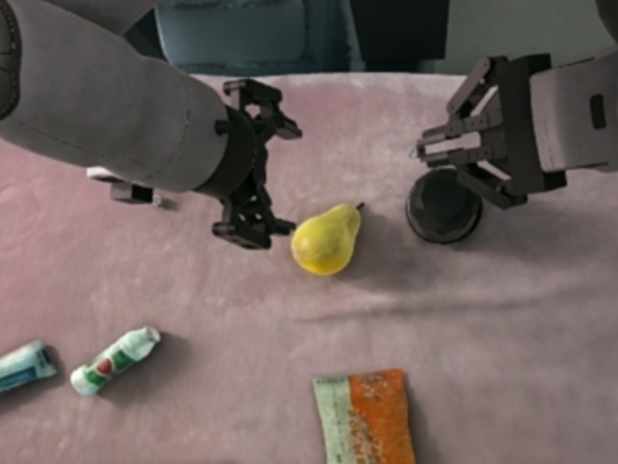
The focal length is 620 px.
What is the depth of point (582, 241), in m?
0.671
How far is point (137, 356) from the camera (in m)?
0.753
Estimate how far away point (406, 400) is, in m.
0.698
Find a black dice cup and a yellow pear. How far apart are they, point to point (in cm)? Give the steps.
Black dice cup: pixel (431, 193), depth ≈ 64.6 cm
Yellow pear: pixel (329, 249), depth ≈ 67.2 cm
Difference across the image ≈ 11.7 cm
Depth difference = 67.2 - 64.6 = 2.6 cm
Distance = √(difference across the image² + depth difference²) = √(11.7² + 2.6²) = 12.0 cm
